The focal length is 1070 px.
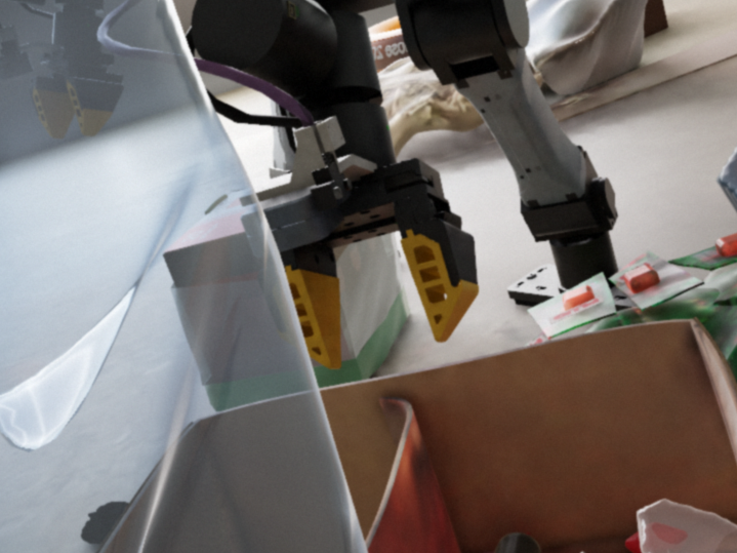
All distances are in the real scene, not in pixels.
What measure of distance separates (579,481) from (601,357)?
9.3 centimetres

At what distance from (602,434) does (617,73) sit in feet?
4.83

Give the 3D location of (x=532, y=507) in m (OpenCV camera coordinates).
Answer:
(0.116, 0.162, 0.748)

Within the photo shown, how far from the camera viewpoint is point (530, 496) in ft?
2.45

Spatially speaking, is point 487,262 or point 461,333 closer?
point 461,333

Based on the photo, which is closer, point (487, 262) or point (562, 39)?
point (487, 262)

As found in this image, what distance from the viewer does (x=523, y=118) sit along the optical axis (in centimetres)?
93.4

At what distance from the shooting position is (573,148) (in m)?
1.02

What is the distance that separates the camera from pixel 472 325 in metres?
1.17

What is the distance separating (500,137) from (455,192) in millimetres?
709

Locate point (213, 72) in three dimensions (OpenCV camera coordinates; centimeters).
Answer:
(-7.7, -10.2, 53.6)

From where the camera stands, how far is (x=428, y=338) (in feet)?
3.85

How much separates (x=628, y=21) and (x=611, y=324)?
3.807ft

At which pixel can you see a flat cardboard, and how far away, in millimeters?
(702,58), 1969 millimeters

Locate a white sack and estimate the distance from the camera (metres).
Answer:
(588, 30), 1.843 metres

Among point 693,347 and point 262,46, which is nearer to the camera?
point 262,46

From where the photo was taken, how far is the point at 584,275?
3.571 ft

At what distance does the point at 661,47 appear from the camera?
2.19 meters

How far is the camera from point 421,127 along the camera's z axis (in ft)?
6.04
